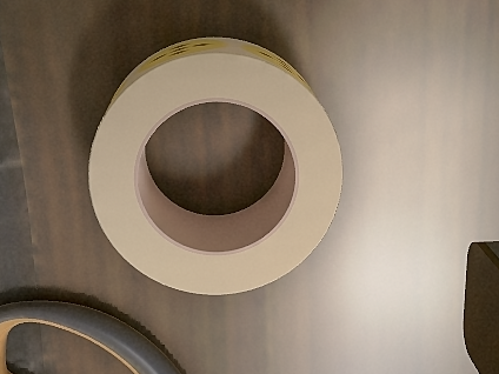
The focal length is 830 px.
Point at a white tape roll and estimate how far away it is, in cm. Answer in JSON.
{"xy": [301, 209], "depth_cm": 21.1}
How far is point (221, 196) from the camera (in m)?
0.237
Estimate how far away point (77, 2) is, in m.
0.220
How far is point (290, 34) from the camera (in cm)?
22.6
